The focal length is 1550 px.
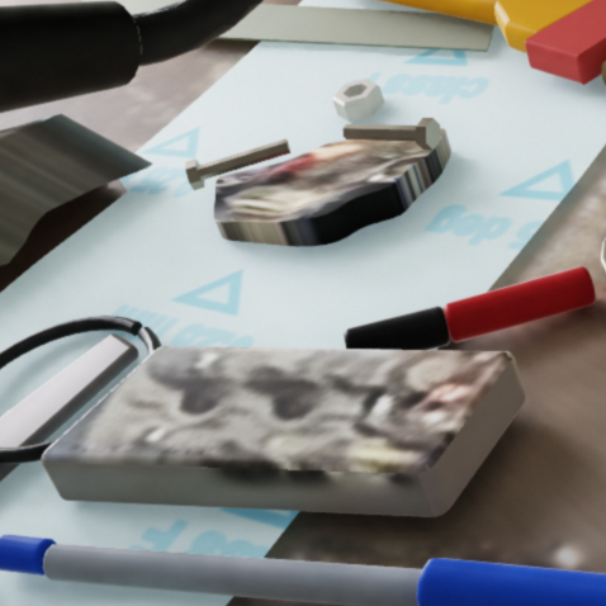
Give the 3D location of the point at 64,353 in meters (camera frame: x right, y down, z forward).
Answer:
(-0.061, 0.013, 0.392)

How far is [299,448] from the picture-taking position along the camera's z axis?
1.019 ft

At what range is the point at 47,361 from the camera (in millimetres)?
391

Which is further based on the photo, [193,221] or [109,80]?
[193,221]

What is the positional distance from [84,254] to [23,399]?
0.215 feet

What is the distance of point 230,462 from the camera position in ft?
1.030

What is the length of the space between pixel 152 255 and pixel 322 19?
118mm

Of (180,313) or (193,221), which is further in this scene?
(193,221)

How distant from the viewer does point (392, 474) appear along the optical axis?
0.298 m

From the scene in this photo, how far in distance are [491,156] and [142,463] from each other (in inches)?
5.28

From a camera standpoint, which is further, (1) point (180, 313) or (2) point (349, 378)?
(1) point (180, 313)

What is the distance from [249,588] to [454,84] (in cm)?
19.0

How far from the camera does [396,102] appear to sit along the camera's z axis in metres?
0.440

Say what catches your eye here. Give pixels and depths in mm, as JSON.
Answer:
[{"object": "mottled rectangular block", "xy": [212, 438], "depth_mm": 322}, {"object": "orange paint brush", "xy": [559, 22], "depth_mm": 421}]

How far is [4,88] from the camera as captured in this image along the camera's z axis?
3.78 inches

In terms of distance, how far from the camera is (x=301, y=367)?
33.1 cm

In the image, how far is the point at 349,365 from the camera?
0.327 meters

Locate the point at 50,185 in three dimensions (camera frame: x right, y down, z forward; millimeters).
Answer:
(-70, -33, 431)
